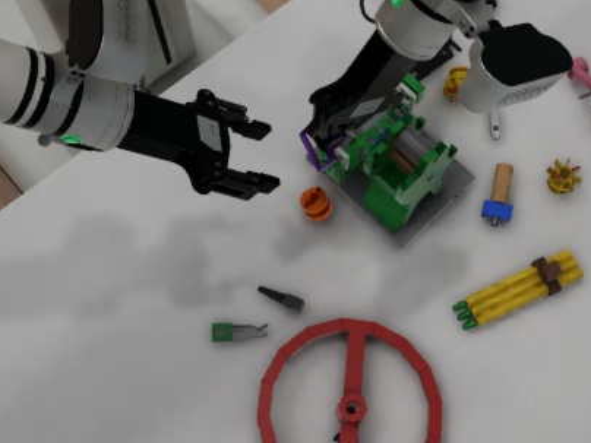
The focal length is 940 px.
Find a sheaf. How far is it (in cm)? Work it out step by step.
Pixel: (556, 275)
Edges: (472, 313), (576, 261)
Size in the image = √((576 - 472)² + (313 - 261)²) = 116 px
True size ≈ 12.1 cm
Depth = focal length × true size / size in the image = 940 × 12.1 / 116 = 98.1 cm
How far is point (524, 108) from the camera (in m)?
1.03
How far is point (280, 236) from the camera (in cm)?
96.9
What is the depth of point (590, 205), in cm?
99.3
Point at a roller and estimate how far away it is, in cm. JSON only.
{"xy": [414, 142], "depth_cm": 85.7}
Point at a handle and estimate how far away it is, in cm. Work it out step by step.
Pixel: (501, 192)
Edges: (494, 226), (504, 163)
Size in the image = √((504 - 494)² + (226 - 163)²) = 64 px
True size ≈ 6.7 cm
Depth = focal length × true size / size in the image = 940 × 6.7 / 64 = 98.4 cm
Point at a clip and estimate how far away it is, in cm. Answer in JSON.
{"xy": [217, 338], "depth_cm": 91.8}
